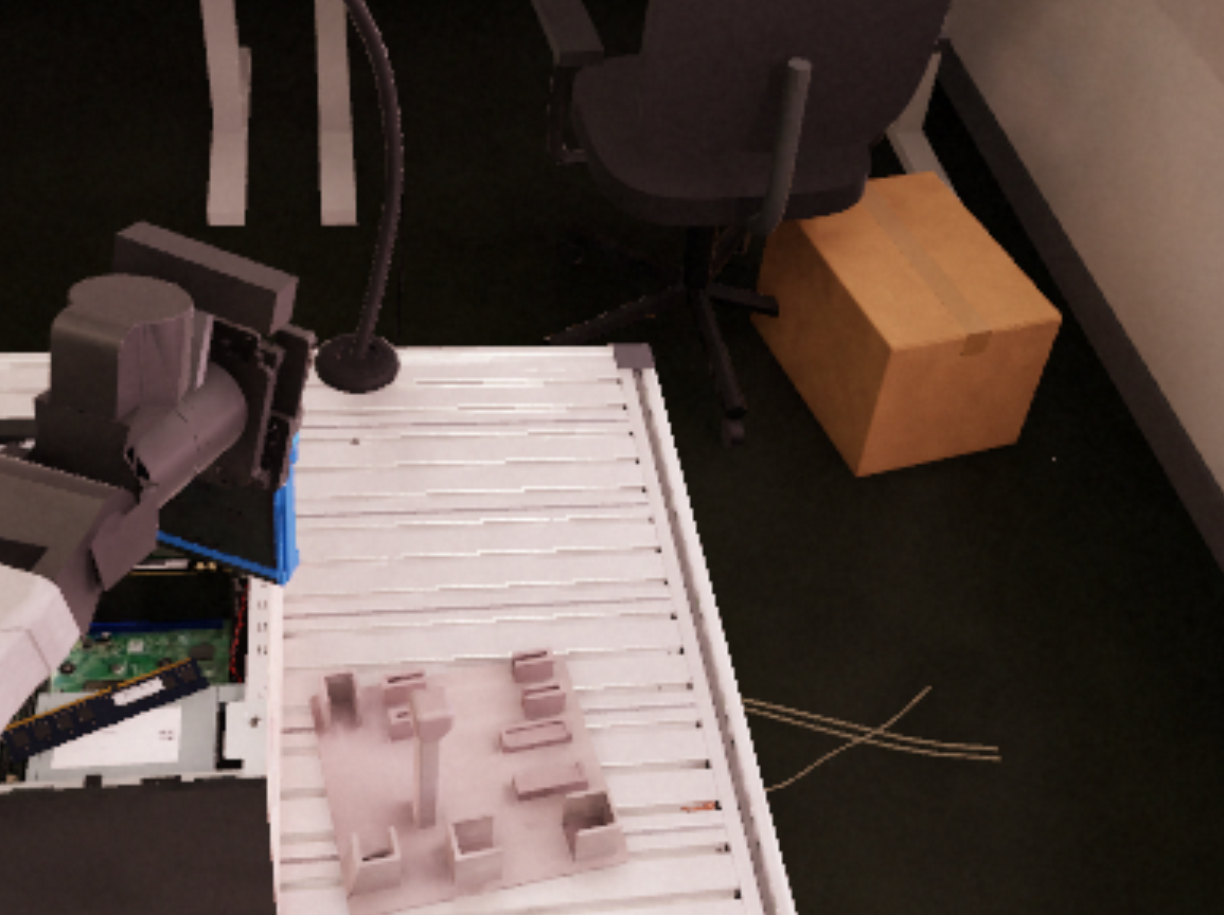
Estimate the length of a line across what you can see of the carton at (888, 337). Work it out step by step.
Physical size ≈ 45.0 cm
Edge pixels: (801, 396), (1010, 257)
Size in pixels = √((1010 − 801)² + (396 − 257)²) = 251 px
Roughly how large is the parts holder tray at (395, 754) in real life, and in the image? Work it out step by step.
Physical size ≈ 21.6 cm
Edge pixels: (328, 798), (593, 745)
Size in pixels = √((593 − 328)² + (798 − 745)²) = 270 px
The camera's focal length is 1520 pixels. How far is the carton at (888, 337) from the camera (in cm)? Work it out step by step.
Distance from the camera = focal length × physical size / size in pixels = 1520 × 45.0 / 251 = 272.5 cm
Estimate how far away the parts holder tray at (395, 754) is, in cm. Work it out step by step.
Distance from the camera = focal length × physical size / size in pixels = 1520 × 21.6 / 270 = 121.6 cm
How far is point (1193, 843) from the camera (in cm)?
222.2
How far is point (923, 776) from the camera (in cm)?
225.6
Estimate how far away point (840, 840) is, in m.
2.161
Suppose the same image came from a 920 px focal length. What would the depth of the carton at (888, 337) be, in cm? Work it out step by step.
Distance from the camera = focal length × physical size / size in pixels = 920 × 45.0 / 251 = 164.9 cm
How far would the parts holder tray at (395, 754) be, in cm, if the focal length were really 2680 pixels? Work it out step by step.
Distance from the camera = focal length × physical size / size in pixels = 2680 × 21.6 / 270 = 214.4 cm
